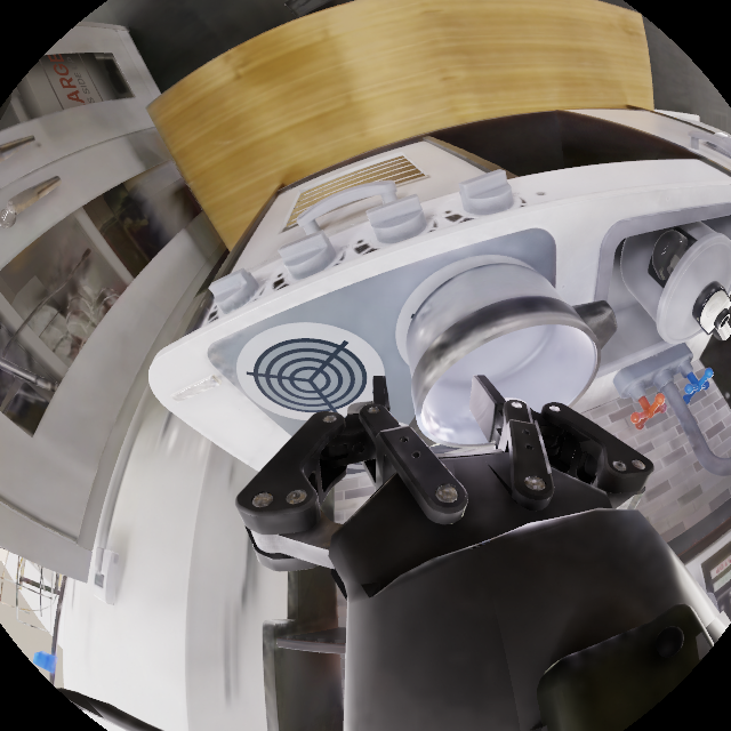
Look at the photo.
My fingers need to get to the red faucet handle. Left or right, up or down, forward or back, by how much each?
Right 26.9 cm; down 7.5 cm; forward 5.5 cm

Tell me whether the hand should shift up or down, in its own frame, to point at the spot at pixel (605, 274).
Up

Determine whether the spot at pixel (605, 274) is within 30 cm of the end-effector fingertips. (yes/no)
Yes

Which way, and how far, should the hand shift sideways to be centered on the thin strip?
Left 17.3 cm

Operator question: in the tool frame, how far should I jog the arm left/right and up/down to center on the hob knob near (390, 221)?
Left 1.9 cm; up 9.8 cm

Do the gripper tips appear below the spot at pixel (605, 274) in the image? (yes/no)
Yes

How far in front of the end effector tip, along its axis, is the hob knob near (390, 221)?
6.5 cm

